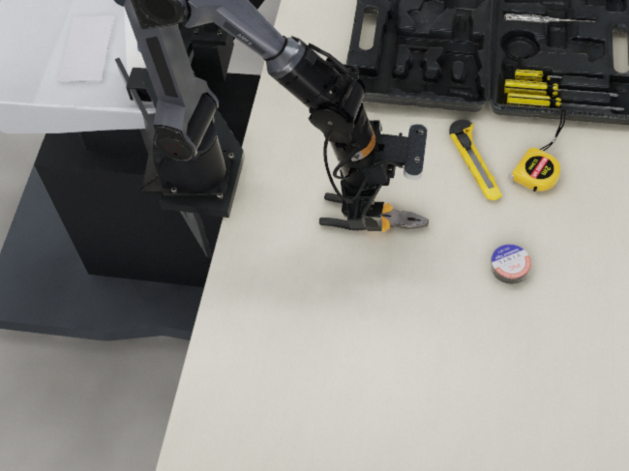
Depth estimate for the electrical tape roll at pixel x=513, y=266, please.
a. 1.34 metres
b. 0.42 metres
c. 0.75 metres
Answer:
a.
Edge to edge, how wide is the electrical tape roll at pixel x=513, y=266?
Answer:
0.05 metres
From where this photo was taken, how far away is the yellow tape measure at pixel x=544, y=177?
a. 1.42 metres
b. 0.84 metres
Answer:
a.
